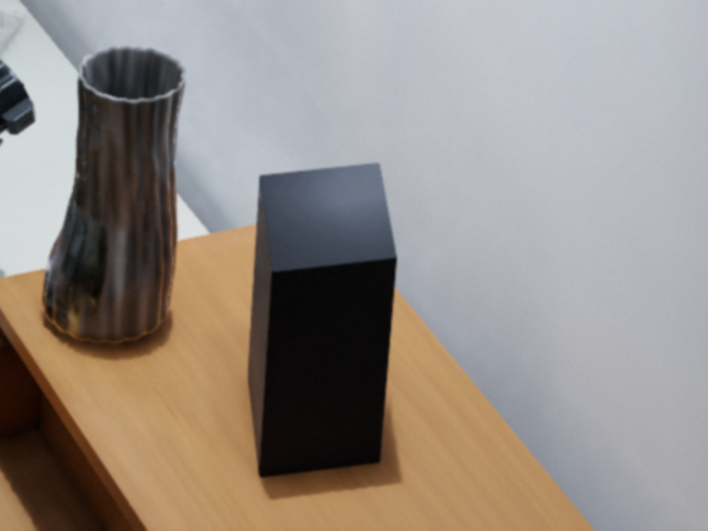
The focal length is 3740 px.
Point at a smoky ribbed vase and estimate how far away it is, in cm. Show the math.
Pixel: (124, 160)
Opposite edges: (99, 341), (143, 47)
Apparent size = sqrt((143 - 99)^2 + (341 - 47)^2) = 297 px
Physical size: about 24.1 cm
Distance = focal length * physical size / apparent size = 3740 * 24.1 / 297 = 303.5 cm
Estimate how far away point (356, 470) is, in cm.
286.9
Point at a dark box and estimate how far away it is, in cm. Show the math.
Pixel: (310, 226)
Opposite edges: (312, 470), (331, 168)
Apparent size = sqrt((331 - 312)^2 + (470 - 168)^2) = 303 px
Physical size: about 23.2 cm
Distance = focal length * physical size / apparent size = 3740 * 23.2 / 303 = 286.4 cm
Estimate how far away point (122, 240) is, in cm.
294.7
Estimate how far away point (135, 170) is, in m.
2.910
